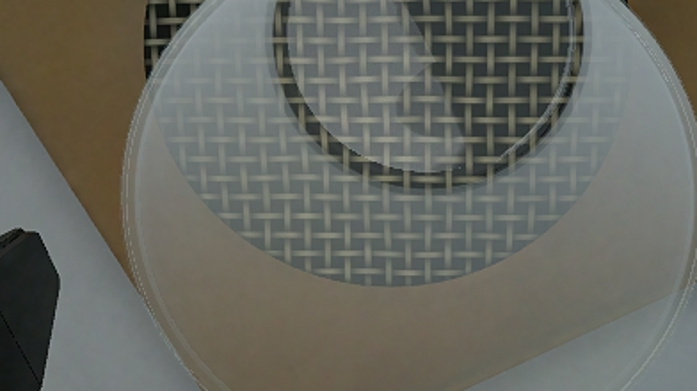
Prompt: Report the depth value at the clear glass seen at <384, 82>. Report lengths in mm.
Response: About 261 mm.

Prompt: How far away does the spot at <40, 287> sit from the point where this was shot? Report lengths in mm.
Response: About 152 mm.

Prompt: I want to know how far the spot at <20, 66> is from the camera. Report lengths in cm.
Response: About 27.0 cm.

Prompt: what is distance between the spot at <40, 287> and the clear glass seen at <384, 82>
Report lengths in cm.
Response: About 12.3 cm.

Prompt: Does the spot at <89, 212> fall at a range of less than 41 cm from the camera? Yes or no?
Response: Yes.

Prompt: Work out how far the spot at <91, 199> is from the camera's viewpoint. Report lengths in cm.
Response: About 27.8 cm.

